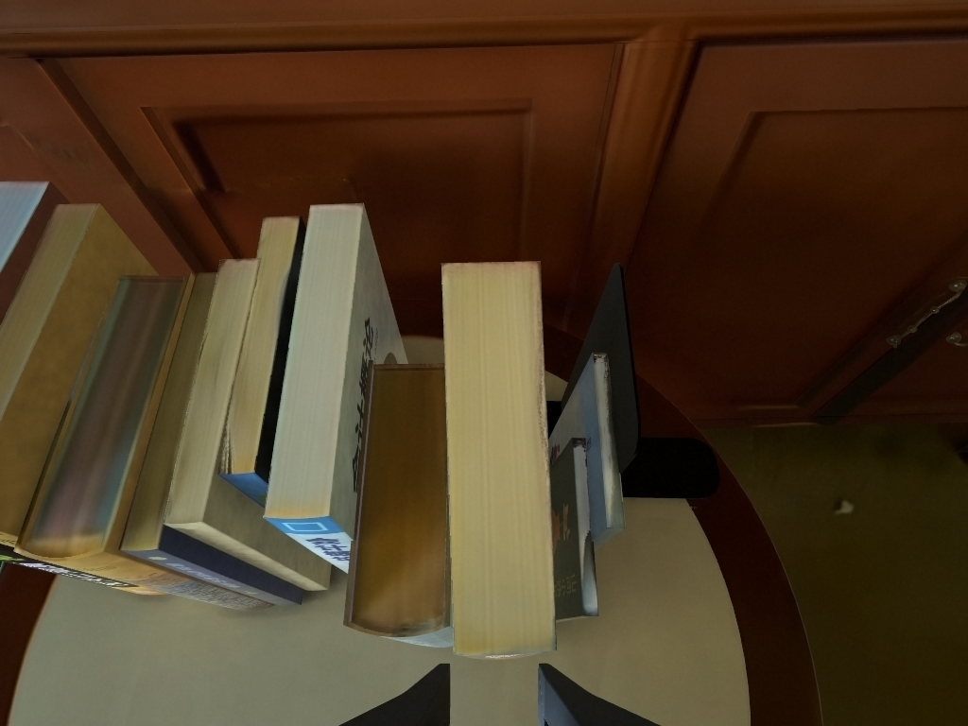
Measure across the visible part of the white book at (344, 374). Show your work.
Real span ≈ 17.6 cm
Edges: (318, 554), (368, 219)
Apparent span = √((368 - 318)² + (554 - 219)²) = 339 px
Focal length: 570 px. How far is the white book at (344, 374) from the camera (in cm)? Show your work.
Distance = focal length · real span / apparent span = 570 · 17.6 / 339 = 29.6 cm
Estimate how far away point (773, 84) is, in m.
0.357
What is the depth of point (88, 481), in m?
0.251
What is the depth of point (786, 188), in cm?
44.4
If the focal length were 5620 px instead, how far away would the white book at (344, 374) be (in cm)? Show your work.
Distance = focal length · real span / apparent span = 5620 · 17.6 / 339 = 291.8 cm
